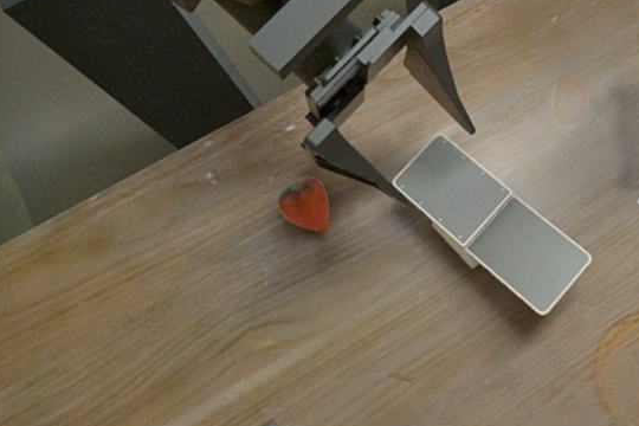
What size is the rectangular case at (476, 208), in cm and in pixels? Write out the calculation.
Real size ≈ 16.5 cm
Edges: (415, 156), (569, 288)
Apparent size = √((569 - 415)² + (288 - 156)²) = 203 px
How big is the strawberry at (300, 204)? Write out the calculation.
Real size ≈ 4.5 cm
Edges: (276, 204), (328, 204)
Apparent size = 328 - 276 = 52 px
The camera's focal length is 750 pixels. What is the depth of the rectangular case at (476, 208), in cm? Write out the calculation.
Distance from the camera = focal length × real size / apparent size = 750 × 16.5 / 203 = 61.0 cm
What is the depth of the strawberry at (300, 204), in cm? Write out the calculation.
Distance from the camera = focal length × real size / apparent size = 750 × 4.5 / 52 = 64.9 cm
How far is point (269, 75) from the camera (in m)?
1.666
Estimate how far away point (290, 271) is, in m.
0.662
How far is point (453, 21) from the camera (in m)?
0.733
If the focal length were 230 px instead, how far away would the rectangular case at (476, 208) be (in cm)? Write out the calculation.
Distance from the camera = focal length × real size / apparent size = 230 × 16.5 / 203 = 18.7 cm
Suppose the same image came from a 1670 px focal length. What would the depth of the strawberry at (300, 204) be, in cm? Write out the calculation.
Distance from the camera = focal length × real size / apparent size = 1670 × 4.5 / 52 = 144.5 cm
